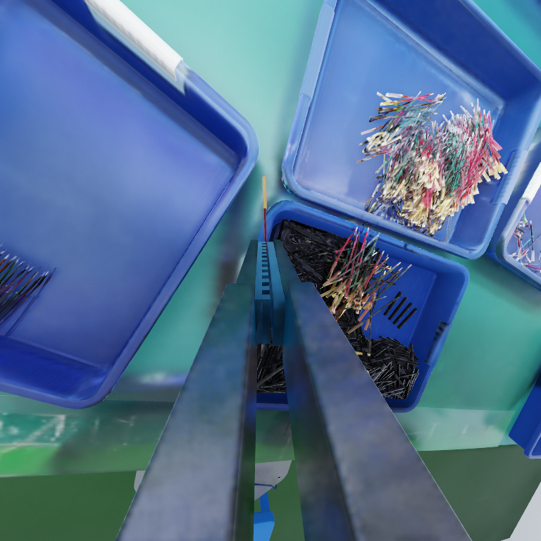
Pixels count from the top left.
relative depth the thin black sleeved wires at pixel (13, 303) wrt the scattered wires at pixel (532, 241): -4 in
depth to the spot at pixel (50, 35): 4 in
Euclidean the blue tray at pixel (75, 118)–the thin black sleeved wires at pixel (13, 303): 5 in
